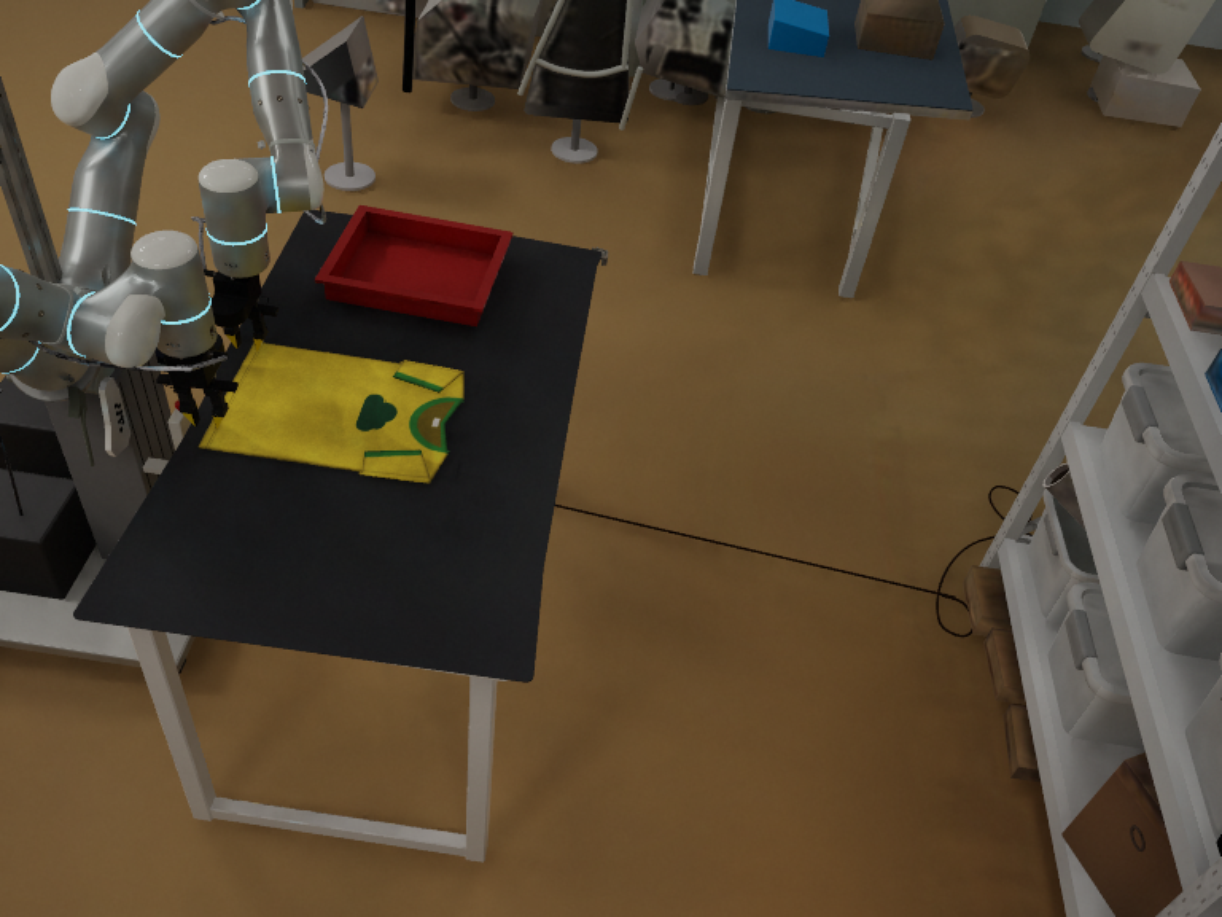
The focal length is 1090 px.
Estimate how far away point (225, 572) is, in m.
1.761
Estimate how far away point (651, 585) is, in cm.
279.0
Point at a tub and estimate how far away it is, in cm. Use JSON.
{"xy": [365, 273], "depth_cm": 234.8}
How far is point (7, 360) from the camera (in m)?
1.842
